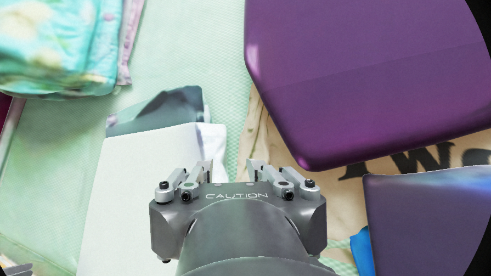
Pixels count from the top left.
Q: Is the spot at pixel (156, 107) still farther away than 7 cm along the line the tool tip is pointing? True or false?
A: true
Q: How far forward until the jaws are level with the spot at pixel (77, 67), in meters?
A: around 0.173 m
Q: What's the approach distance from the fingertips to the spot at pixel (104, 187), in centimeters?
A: around 16.4 cm
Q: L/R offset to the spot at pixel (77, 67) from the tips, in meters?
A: 0.273 m to the left
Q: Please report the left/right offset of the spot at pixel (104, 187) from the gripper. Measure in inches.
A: 8.8 in to the left
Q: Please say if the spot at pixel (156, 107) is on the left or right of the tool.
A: left
